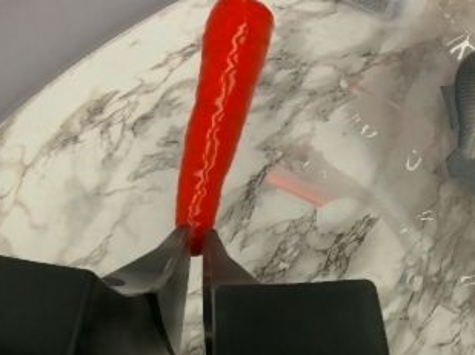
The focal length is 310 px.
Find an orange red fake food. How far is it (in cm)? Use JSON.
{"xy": [240, 31], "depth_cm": 15.7}
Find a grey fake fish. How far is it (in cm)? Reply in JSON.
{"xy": [465, 105], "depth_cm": 25.3}
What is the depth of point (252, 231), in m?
0.247
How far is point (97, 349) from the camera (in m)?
0.033
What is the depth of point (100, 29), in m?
0.321
